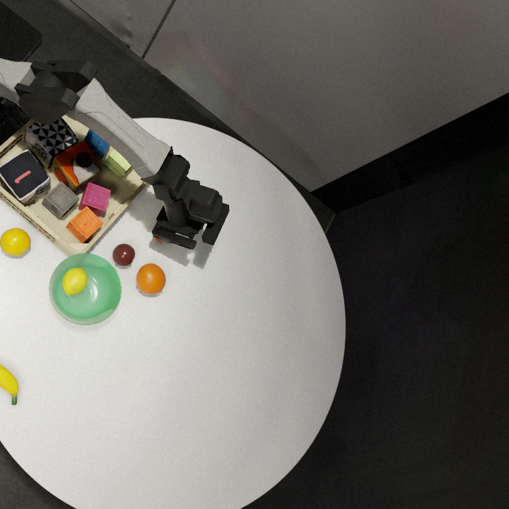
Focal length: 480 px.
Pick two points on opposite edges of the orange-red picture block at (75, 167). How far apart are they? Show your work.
Real span ≈ 10.5 cm
Endpoints: (57, 179), (95, 156)
Apparent span = √((95 − 57)² + (179 − 156)²) = 44 px
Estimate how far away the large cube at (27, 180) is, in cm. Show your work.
Real span ≈ 10.1 cm
Endpoints: (11, 158), (39, 196)
Apparent span = √((39 − 11)² + (196 − 158)²) = 47 px
Depth = focal length × real span / apparent span = 480 × 10.1 / 47 = 103.1 cm
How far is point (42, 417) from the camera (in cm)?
100.2
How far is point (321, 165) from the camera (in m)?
2.161
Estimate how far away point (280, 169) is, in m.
2.326
